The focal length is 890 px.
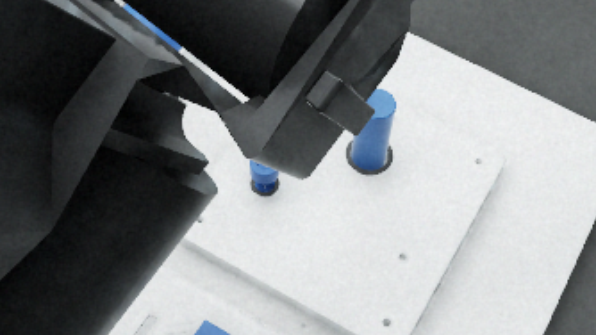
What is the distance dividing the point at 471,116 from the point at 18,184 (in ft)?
0.994

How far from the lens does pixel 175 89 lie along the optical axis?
182 mm

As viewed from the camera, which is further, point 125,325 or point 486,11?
point 486,11

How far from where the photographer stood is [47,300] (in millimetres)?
196

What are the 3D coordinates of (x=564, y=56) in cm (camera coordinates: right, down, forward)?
(14.0, -5.9, 45.8)

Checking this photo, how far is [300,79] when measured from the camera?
188mm

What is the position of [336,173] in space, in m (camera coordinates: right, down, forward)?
(0.017, 0.003, 0.400)

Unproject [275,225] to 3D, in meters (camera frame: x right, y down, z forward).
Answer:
(-0.009, 0.025, 0.386)

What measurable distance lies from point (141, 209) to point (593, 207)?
0.268 m

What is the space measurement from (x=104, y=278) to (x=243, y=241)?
183mm

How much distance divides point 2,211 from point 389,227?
0.250 meters

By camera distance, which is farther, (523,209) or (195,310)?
(523,209)

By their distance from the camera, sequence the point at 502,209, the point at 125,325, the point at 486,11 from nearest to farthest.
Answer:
the point at 125,325 < the point at 502,209 < the point at 486,11

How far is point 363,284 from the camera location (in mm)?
373

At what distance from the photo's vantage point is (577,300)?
15.25 inches

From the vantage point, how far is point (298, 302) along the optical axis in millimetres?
369

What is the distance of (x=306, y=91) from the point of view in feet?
0.607

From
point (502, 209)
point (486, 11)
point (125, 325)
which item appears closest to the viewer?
point (125, 325)

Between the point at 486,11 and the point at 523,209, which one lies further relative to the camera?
the point at 486,11

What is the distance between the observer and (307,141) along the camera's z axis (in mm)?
203

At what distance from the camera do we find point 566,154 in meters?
0.419
